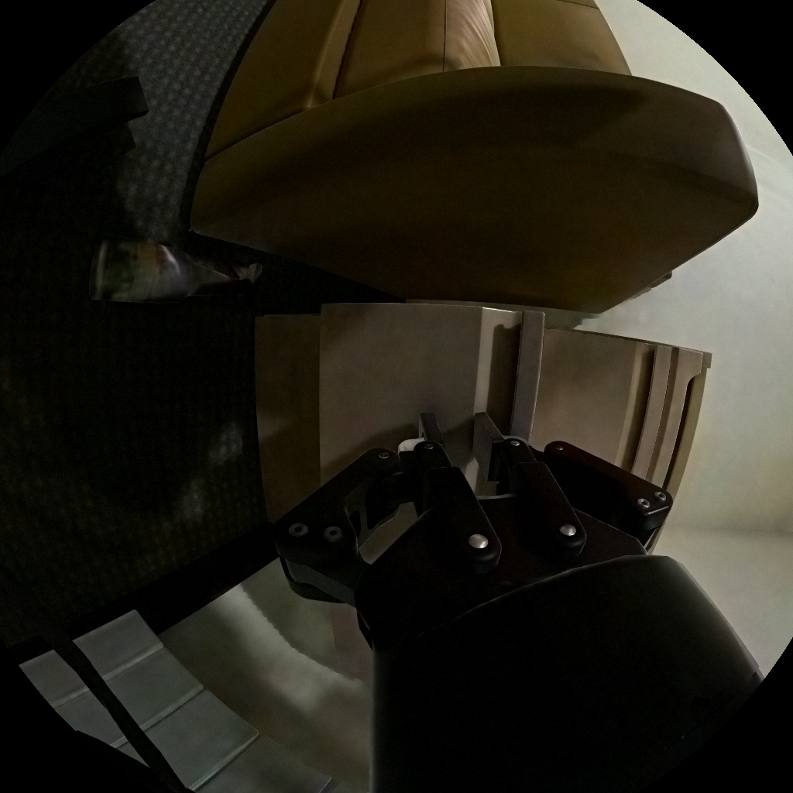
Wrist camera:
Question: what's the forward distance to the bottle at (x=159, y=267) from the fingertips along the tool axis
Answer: roughly 221 millimetres

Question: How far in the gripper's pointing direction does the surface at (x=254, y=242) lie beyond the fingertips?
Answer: roughly 279 millimetres

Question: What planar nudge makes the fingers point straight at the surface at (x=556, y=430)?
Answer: right 146 millimetres; down 68 millimetres

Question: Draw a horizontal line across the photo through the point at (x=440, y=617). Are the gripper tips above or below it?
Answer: above

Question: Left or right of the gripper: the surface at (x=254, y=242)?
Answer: left

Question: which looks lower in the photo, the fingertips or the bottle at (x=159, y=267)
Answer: the fingertips

